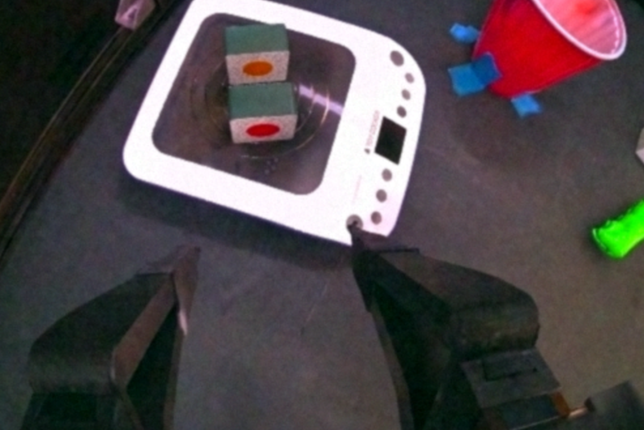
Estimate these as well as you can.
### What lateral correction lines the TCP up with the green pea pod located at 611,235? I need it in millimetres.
right: 279 mm

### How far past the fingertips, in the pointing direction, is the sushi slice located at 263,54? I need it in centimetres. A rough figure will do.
12 cm

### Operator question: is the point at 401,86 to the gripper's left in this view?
nope

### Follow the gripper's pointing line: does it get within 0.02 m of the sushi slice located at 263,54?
nope

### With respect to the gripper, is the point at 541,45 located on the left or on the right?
right

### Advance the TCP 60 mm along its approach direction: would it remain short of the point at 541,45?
yep

